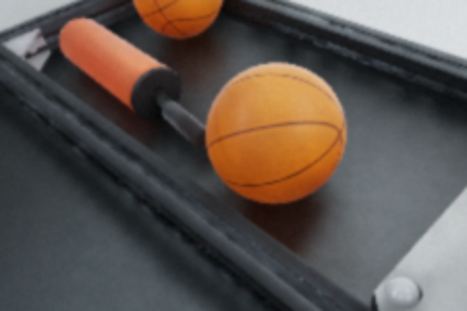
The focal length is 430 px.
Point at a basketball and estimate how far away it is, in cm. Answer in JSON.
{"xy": [181, 5], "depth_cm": 29.2}
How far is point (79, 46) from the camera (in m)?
0.282
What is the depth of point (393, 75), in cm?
27.1
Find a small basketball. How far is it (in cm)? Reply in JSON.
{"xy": [277, 125], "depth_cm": 16.7}
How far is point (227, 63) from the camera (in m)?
0.306
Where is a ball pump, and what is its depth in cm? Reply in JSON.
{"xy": [156, 100], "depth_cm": 25.5}
